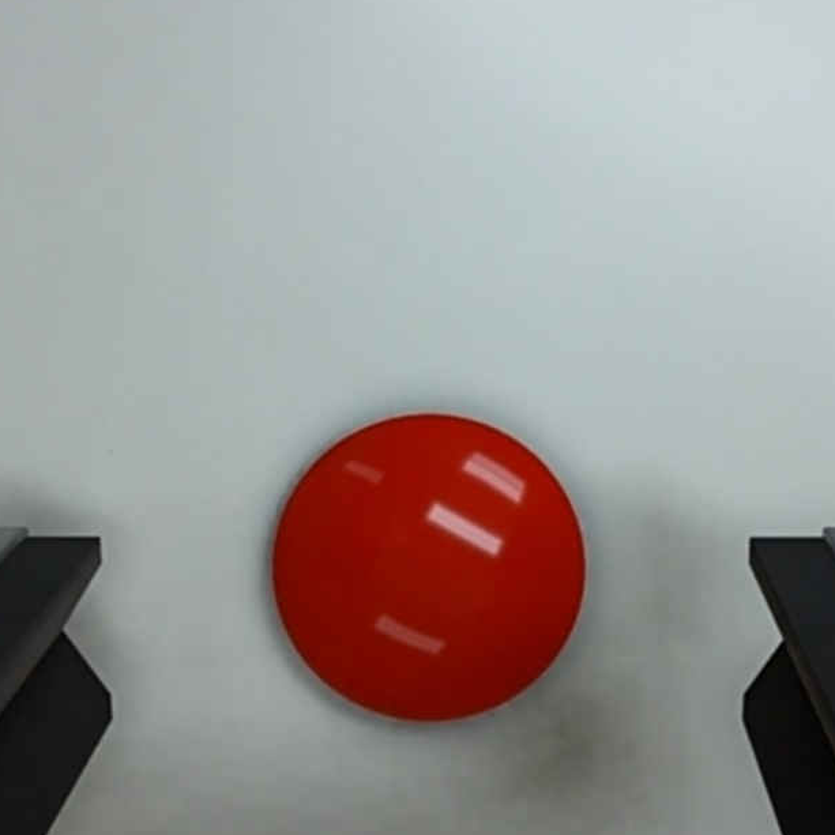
**Question:** State the up/down offset of the spot at (x=458, y=94) from the gripper's pointing line in the tool frame. (Unit: cm)
**Answer:** Up by 5.2 centimetres

**Question:** What is the distance between the camera and the spot at (x=458, y=94)? (Unit: cm)
**Answer:** Around 16.4 centimetres

**Question:** If we only count the gripper's forward direction, how far is the red magnet at pixel (x=452, y=560) from the fingertips? (Unit: cm)
**Answer:** Around 1.7 centimetres

